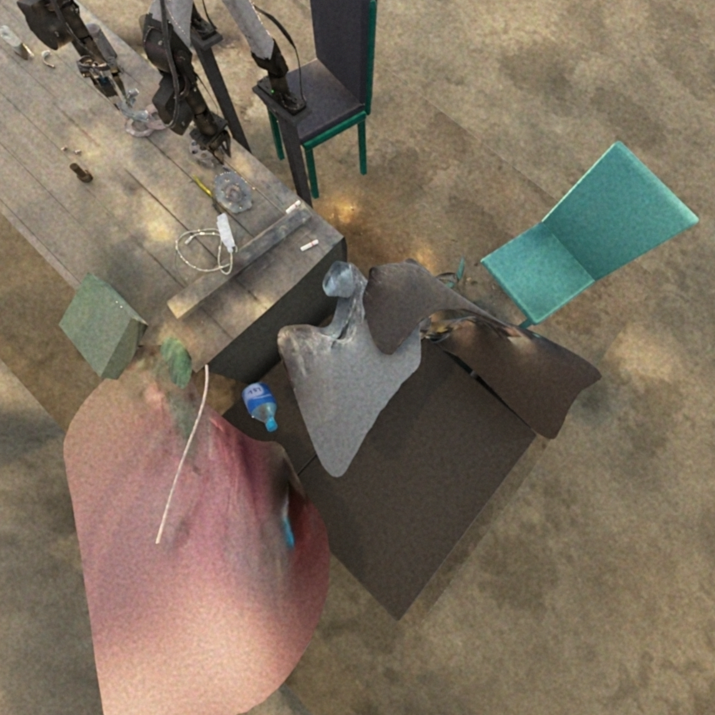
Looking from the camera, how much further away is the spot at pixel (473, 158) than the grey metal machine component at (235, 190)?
about 0.968 m
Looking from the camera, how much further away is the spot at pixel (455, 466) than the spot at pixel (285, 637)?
about 0.298 m
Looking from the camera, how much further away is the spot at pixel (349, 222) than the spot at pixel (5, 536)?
about 0.816 m
